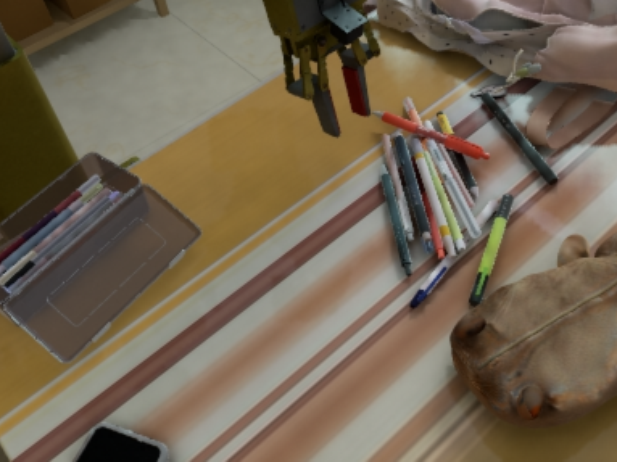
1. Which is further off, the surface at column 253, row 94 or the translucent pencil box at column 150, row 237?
surface at column 253, row 94
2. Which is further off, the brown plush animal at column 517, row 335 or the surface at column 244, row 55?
surface at column 244, row 55
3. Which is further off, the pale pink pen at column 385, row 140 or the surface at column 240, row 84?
surface at column 240, row 84
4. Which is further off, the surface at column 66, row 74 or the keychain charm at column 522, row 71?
surface at column 66, row 74
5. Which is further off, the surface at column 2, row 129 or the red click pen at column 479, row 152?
surface at column 2, row 129
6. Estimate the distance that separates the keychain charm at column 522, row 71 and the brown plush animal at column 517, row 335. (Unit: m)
0.344
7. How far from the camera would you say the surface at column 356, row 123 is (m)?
0.808
